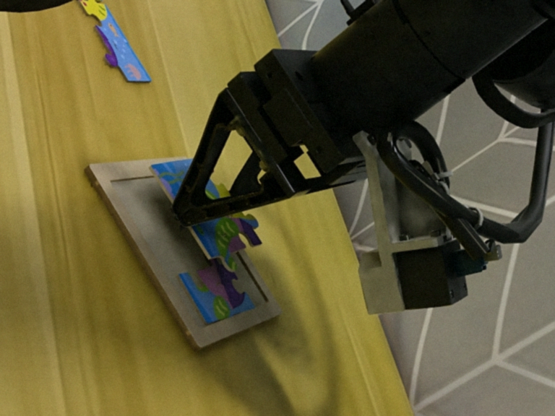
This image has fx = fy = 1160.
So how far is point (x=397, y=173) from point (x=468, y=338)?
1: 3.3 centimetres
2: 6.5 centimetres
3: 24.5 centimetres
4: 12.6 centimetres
3

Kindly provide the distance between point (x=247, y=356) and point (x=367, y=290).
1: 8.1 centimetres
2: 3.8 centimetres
1

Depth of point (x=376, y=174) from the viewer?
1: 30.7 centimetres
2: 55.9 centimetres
2

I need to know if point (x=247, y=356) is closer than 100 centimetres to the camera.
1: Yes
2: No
1

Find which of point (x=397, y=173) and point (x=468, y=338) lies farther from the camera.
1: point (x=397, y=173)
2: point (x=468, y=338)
2

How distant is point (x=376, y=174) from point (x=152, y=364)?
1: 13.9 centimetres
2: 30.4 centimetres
1

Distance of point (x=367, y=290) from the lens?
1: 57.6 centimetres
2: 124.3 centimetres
1

